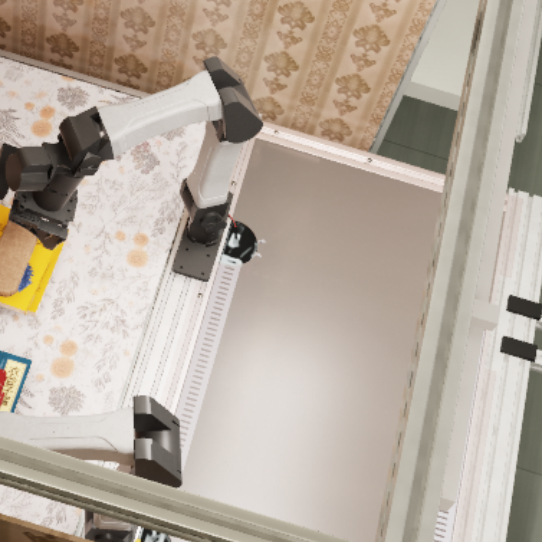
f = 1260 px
(1) I'd like the distance from the camera to the brown elongated case near <20, 243>. Round it.
Solution: Roughly 2.2 m from the viewpoint.
(2) What's the camera depth reading for pixel <452, 252>? Round it.
Solution: It's about 1.2 m away.
(3) Camera distance of pixel <105, 42>? Round it.
Solution: Depth: 2.4 m.
(4) What is the distance between the camera and pixel <115, 53>? Round it.
Solution: Looks like 2.4 m.
(5) Is the camera more than 2 m away from pixel <528, 403>? Reply YES or NO.
Solution: YES
(6) Give the depth of pixel <145, 88> relative to the camera. Round it.
Solution: Its depth is about 2.5 m.
(7) From this vantage point, how far off is pixel <388, 15>? Round it.
Solution: Its depth is about 2.2 m.
(8) how far pixel <145, 88> from the brown elongated case near <20, 243>
Round it.
Solution: I get 0.5 m.
